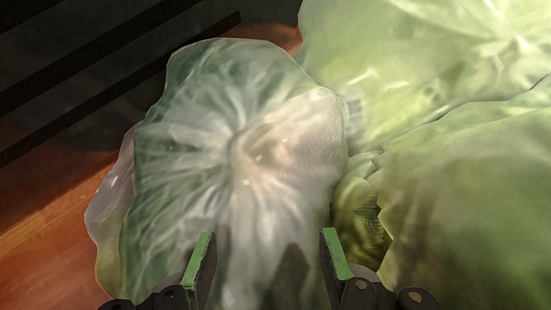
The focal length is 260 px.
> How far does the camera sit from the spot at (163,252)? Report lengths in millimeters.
Approximately 163 millimeters
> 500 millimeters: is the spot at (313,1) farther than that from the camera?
No
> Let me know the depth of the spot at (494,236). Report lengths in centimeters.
Approximately 9.4 centimeters
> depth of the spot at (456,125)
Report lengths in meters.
Approximately 0.174 meters
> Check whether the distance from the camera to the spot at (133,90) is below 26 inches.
Yes
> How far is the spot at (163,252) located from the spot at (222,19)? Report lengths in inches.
Approximately 9.0 inches
